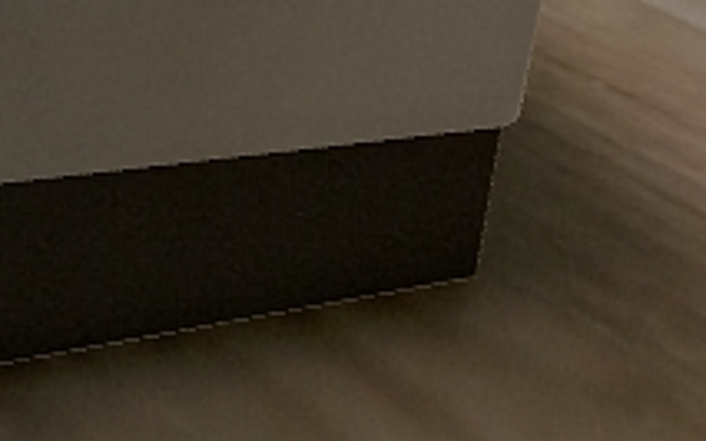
the depth at the spot at pixel (664, 303)?
Options: 11 cm | 7 cm
11 cm
the depth at the spot at pixel (412, 71)?
Options: 9 cm | 14 cm | 5 cm
9 cm
the depth at the spot at pixel (657, 439)?
Options: 36 cm | 9 cm | 18 cm
9 cm
